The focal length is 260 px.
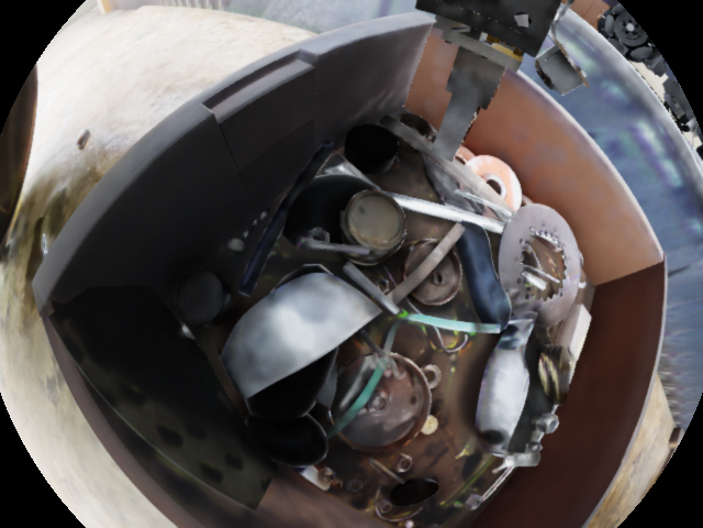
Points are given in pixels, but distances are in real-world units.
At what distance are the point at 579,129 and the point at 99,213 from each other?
0.272 m

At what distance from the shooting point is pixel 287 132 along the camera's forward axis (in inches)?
4.94

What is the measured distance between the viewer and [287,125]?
12.1cm

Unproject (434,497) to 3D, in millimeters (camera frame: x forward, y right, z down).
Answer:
(116, 56, 157)

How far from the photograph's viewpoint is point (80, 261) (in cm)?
6.2

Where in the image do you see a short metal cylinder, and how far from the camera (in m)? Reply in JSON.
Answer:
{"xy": [365, 216], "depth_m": 0.142}

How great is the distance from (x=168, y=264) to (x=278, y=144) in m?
0.091

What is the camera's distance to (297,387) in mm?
107

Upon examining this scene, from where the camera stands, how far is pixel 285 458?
0.097 m

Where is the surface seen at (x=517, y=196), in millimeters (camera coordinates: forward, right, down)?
(180, 140, -57)

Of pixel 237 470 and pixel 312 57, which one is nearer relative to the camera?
pixel 237 470

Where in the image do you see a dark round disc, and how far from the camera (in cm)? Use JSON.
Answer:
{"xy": [211, 304], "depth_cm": 12.4}

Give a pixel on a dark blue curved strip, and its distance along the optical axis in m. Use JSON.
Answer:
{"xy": [473, 244], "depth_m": 0.161}

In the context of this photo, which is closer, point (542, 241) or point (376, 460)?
point (376, 460)

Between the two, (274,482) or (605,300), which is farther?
(605,300)

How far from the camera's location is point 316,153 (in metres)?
0.154

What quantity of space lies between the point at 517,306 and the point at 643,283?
0.451ft

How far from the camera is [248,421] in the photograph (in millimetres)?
108

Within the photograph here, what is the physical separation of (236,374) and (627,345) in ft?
0.857

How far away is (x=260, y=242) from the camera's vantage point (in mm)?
136
